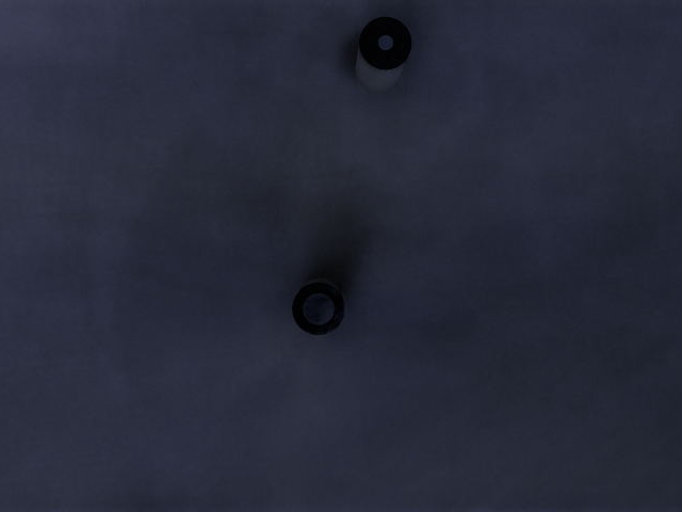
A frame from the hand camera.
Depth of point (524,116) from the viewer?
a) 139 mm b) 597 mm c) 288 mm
a)
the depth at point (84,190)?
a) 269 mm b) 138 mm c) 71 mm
b)
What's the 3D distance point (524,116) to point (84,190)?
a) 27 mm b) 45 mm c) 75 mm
c)
